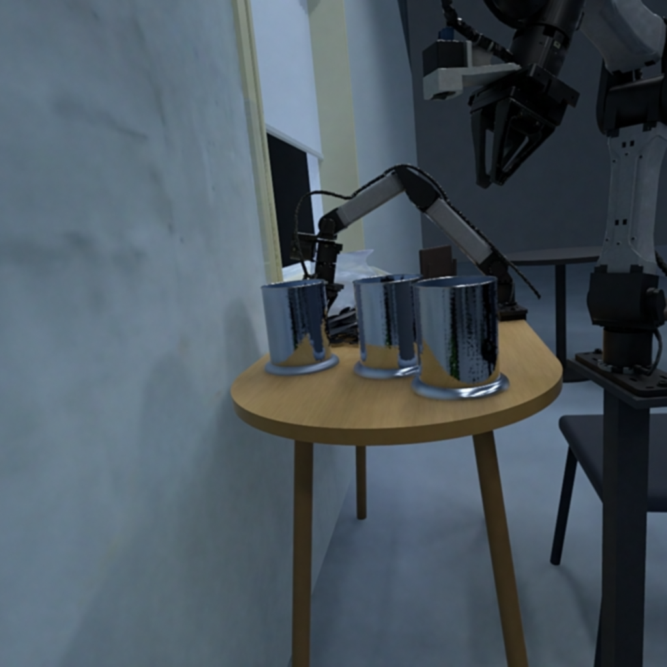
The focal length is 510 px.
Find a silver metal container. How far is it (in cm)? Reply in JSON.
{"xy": [441, 333], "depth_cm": 74.8}
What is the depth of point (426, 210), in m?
1.290
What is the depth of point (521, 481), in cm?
193.1
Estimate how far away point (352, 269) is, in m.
1.432
